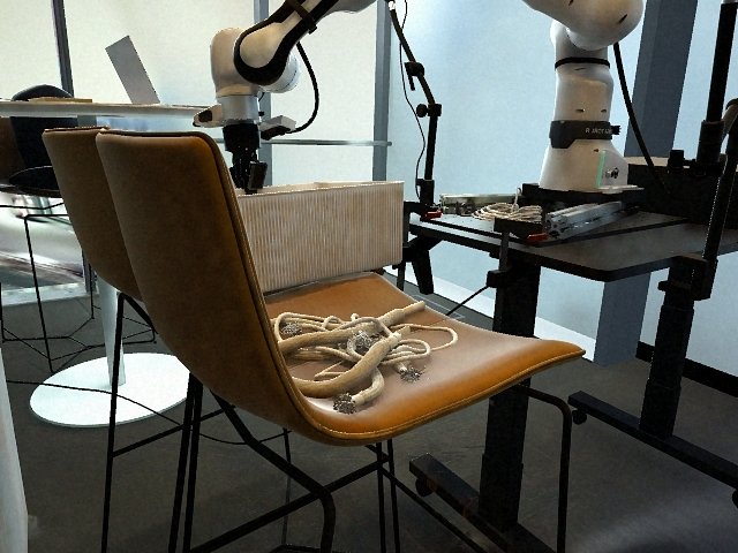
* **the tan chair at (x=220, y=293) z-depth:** 0.43m
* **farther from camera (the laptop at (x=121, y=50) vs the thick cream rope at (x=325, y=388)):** The laptop
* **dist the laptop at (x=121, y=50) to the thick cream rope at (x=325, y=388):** 1.64m
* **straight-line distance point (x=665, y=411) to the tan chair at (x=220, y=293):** 1.60m
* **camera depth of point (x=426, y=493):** 1.49m
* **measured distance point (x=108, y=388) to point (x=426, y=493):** 1.29m
